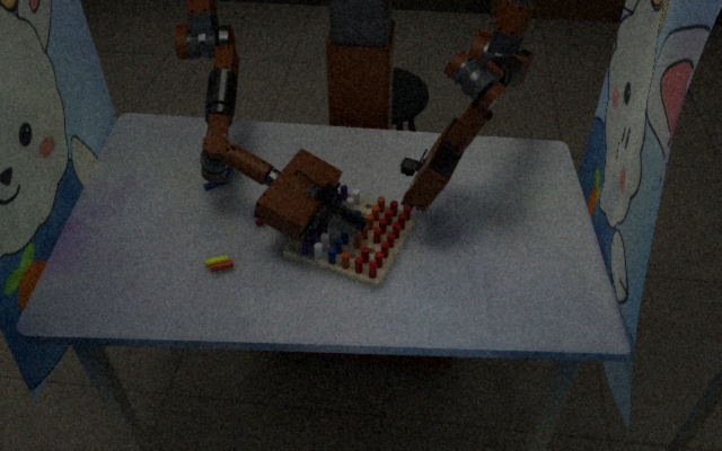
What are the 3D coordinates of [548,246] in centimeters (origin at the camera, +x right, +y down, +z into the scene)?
(34.5, 3.8, 121.1)

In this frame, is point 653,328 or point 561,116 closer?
point 653,328

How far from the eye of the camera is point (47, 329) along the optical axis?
1.08 meters

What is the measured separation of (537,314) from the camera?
3.604ft

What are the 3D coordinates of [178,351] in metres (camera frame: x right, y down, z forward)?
(-0.536, 0.370, 1.939)

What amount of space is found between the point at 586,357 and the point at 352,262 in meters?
0.42

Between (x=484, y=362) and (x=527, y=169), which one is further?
(x=484, y=362)

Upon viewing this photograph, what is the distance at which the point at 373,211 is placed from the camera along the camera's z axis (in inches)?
48.09

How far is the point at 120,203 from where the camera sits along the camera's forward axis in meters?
1.30

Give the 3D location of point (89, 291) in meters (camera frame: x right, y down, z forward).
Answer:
(-0.469, 0.114, 1.139)

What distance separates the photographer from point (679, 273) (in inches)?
84.58

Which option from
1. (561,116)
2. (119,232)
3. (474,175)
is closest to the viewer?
(119,232)

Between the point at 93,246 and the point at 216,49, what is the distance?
45.5 cm

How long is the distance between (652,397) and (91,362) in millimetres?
1454

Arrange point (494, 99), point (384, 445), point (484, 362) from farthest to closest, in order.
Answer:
point (484, 362), point (384, 445), point (494, 99)

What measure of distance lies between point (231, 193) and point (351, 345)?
17.46 inches

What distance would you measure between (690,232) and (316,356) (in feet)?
4.50

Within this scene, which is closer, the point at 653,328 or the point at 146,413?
the point at 146,413

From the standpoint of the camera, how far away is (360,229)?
1.14 metres

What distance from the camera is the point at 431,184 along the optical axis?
1.09 meters

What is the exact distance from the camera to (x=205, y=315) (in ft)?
3.61

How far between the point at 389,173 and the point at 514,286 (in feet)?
1.22

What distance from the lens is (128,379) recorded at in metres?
1.87
